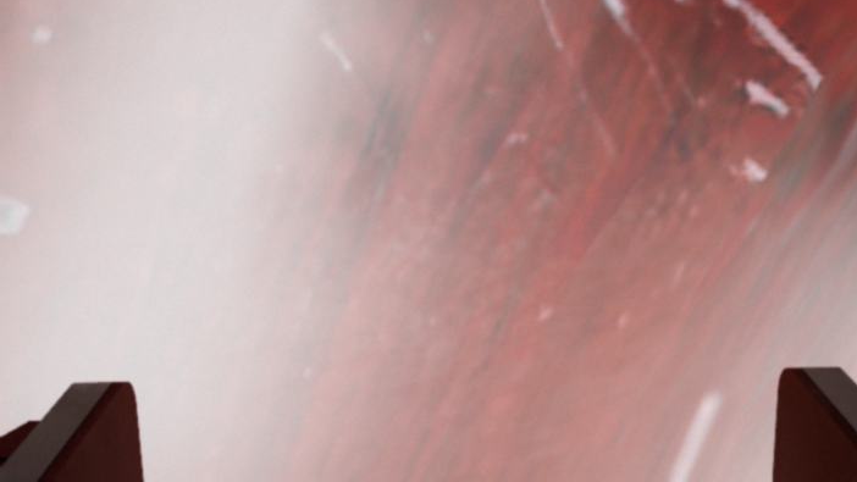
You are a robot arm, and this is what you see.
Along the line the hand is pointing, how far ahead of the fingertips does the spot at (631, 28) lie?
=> about 7.6 centimetres
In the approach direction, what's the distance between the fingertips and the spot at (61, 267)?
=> about 7.7 centimetres
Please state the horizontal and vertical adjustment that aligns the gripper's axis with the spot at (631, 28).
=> right by 3.5 centimetres and up by 4.9 centimetres
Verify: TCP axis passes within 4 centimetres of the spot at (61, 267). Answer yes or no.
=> no
